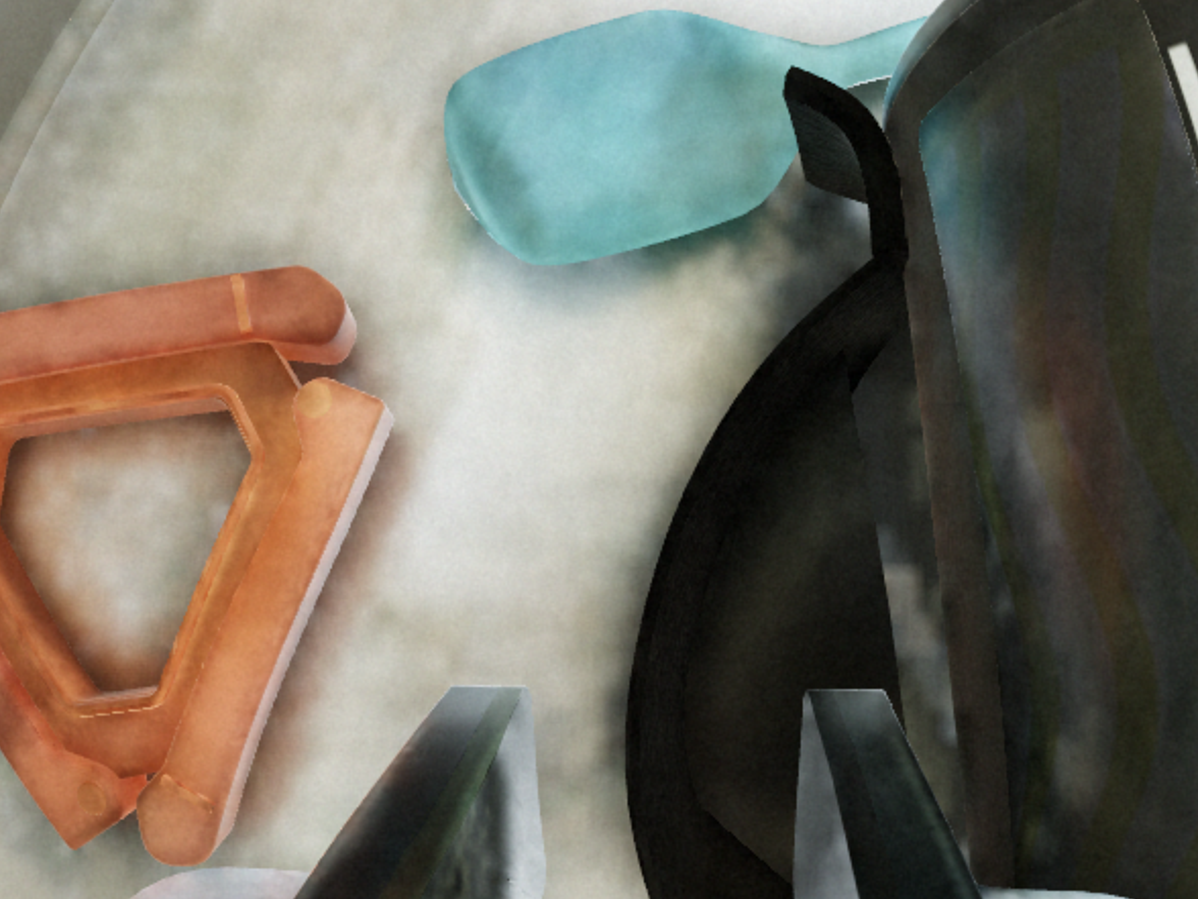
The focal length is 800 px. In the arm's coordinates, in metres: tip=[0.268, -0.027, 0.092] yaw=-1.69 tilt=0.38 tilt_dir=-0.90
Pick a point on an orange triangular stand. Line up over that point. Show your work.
Orange triangular stand: pixel (23, 673)
Spot straight below the gripper: (591, 702)
Gap right in the picture ~ -0.081 m
Gap up in the picture ~ 0.001 m
Picture right, in the arm's axes = (cos(yaw), sin(yaw)) = (cos(-1.69), sin(-1.69)) = (-0.119, -0.993)
Picture up, in the arm's axes = (-sin(yaw), cos(yaw)) = (0.993, -0.119)
Move = gap right * picture right + gap up * picture up = -0.081 * (-0.119, -0.993) + 0.001 * (0.993, -0.119) = (0.011, 0.080) m
Goal = tip + move = (0.268, -0.027) + (0.011, 0.080) = (0.279, 0.053) m
Distance to move = sqrt(0.011**2 + 0.080**2) = 0.081 m
Lined up before the move (within 0.02 m)? 0.081 >= 0.02, so no
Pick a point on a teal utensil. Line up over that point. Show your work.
Teal utensil: pixel (545, 147)
Spot straight below the gripper: (591, 702)
Gap right in the picture ~ -0.010 m
Gap up in the picture ~ 0.082 m
Picture right, in the arm's axes = (cos(yaw), sin(yaw)) = (cos(-1.69), sin(-1.69)) = (-0.119, -0.993)
Picture up, in the arm's axes = (-sin(yaw), cos(yaw)) = (0.993, -0.119)
Move = gap right * picture right + gap up * picture up = -0.010 * (-0.119, -0.993) + 0.082 * (0.993, -0.119) = (0.083, 0.000) m
Goal = tip + move = (0.268, -0.027) + (0.083, 0.000) = (0.351, -0.027) m
Distance to move = sqrt(0.083**2 + 0.000**2) = 0.083 m
Lined up before the move (within 0.02 m)? 0.083 >= 0.02, so no
